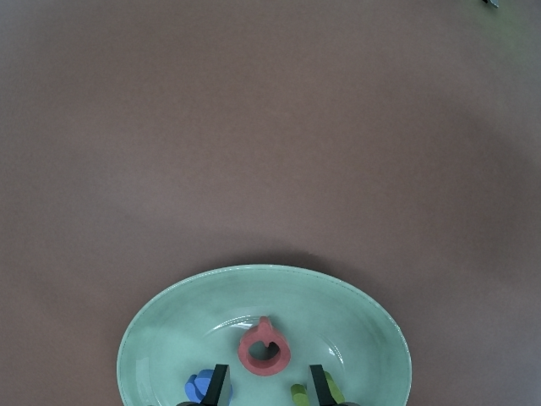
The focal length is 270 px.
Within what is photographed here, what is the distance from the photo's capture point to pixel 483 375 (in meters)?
0.170

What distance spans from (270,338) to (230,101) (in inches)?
6.08

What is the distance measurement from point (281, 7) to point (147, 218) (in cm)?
18.8

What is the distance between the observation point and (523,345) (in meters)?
0.171

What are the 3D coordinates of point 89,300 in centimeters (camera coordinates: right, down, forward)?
(-14.0, 7.5, 16.9)

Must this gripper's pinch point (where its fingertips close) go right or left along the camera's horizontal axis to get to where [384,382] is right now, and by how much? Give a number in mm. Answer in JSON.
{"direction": "right", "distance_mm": 84}

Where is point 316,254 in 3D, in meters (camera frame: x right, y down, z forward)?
(0.030, 0.033, 0.172)

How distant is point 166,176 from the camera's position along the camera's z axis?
0.172m

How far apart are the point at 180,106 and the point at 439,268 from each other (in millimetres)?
220

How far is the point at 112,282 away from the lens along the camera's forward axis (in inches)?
6.69

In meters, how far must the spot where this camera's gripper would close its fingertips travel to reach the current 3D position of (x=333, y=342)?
0.055

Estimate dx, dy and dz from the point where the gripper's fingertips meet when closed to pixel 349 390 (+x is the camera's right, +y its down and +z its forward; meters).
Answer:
(0.060, 0.042, 0.033)

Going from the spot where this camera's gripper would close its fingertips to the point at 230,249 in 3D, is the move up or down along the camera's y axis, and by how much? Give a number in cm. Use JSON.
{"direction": "up", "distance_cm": 6.9}

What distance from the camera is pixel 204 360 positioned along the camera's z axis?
164mm

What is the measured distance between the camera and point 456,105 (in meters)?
0.176

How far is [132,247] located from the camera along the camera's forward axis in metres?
0.171

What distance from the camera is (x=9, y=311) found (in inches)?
6.59

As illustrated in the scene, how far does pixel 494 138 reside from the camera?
17.6cm

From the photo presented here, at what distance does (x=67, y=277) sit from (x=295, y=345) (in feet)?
0.595

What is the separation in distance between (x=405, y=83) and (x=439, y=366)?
0.758 ft

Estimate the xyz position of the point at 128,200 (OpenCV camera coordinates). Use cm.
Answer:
(-9.8, -0.2, 17.2)

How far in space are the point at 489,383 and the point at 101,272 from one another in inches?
14.52
